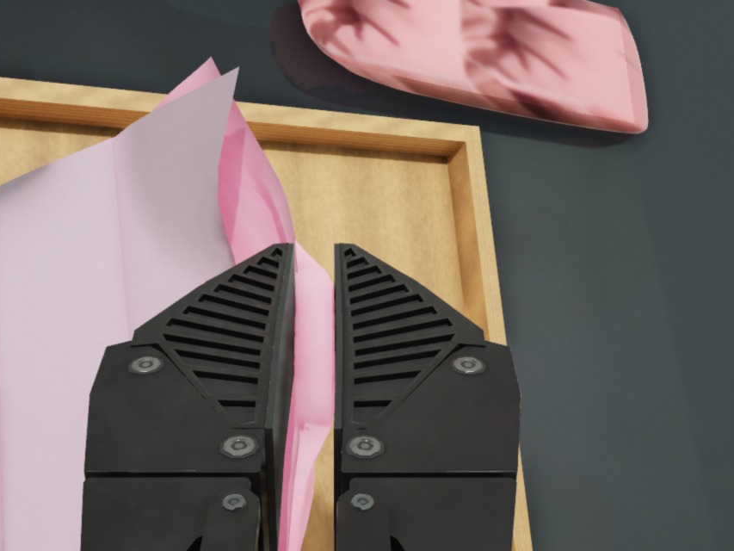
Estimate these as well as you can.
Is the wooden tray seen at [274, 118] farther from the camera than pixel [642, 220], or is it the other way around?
Pixel [642, 220]
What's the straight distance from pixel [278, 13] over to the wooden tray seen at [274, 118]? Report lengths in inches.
2.7 in
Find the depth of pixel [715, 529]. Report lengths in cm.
42.8 cm
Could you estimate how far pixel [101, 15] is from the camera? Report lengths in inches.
14.2 in
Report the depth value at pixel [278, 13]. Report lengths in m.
0.397 m
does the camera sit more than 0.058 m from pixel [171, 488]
Yes
